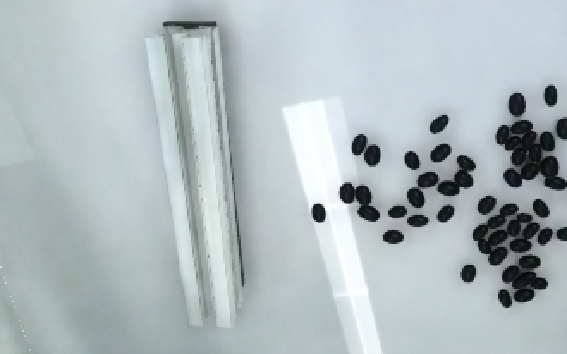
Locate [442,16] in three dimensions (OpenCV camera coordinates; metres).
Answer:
(0.056, -0.056, 0.180)

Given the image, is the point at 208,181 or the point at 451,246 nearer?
the point at 208,181

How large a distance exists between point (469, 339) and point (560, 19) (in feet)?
0.482

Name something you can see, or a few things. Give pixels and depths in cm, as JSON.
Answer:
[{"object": "silver aluminium profile bar", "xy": [193, 74], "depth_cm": 17.8}]

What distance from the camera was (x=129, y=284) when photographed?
0.847ft

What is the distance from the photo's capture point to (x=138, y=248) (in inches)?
9.74

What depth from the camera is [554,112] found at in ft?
0.618

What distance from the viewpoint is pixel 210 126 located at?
186mm

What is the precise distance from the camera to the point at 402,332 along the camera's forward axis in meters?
0.246

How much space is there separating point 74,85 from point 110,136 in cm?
2.4

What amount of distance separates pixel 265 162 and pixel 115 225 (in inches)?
3.07

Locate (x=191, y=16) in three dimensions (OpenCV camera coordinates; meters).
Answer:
(-0.033, -0.059, 0.195)

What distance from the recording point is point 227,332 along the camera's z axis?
0.263 metres

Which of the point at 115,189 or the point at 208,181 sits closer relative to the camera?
the point at 208,181

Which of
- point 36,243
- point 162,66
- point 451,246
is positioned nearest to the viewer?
point 162,66

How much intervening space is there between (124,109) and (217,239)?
6.5cm

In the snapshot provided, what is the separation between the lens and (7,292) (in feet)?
0.891

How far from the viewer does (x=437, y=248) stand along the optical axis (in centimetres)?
22.2
